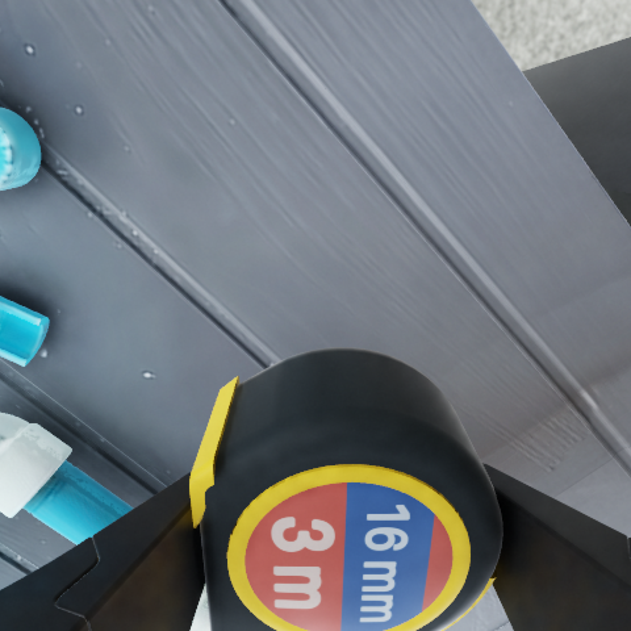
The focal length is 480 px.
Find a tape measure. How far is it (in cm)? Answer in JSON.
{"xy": [334, 442], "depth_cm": 7.4}
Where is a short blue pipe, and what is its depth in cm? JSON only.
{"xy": [21, 143], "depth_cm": 14.9}
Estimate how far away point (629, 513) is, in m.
0.218
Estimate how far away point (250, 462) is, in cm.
7.6
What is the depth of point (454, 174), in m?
0.165
